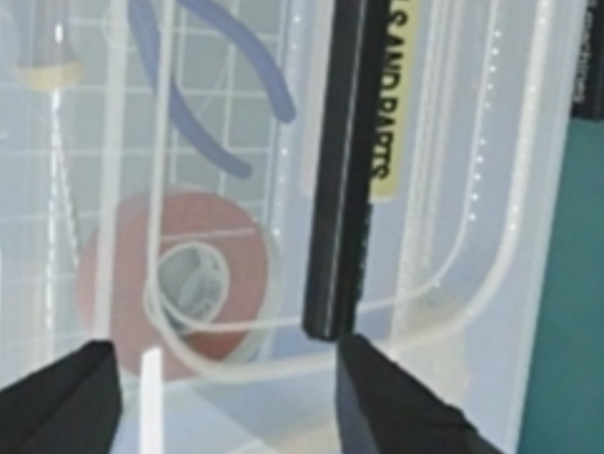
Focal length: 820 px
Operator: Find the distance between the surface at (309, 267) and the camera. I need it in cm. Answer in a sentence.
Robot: The depth of the surface at (309, 267) is 15.8cm.
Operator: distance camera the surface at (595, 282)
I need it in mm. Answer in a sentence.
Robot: The estimated depth of the surface at (595, 282) from the camera is 479mm.
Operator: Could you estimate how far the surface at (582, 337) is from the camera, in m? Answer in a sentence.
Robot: Relative to the camera, the surface at (582, 337) sits at a depth of 0.492m.
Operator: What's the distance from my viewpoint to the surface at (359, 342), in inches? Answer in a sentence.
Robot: The camera sees the surface at (359, 342) at a depth of 4.5in.
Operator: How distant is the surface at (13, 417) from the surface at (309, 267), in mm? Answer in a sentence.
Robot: A string stretched from the surface at (309, 267) to the surface at (13, 417) would measure 74mm.
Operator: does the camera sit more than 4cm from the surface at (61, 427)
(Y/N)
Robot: Y
